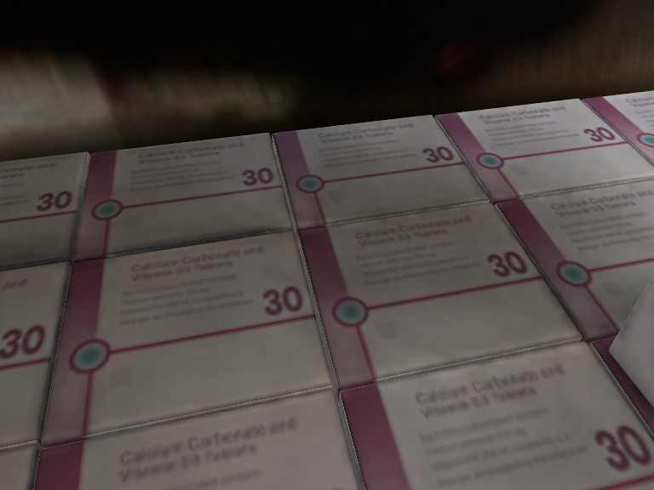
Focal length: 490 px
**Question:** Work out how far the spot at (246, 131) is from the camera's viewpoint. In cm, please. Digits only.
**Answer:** 18.5

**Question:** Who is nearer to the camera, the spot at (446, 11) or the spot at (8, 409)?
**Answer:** spot at (8, 409)

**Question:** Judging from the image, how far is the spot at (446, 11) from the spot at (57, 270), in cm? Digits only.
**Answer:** 14.6

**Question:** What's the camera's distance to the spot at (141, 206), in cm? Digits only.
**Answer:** 14.9

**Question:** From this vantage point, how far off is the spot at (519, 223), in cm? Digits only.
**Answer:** 14.6

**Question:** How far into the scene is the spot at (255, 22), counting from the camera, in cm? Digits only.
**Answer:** 15.8

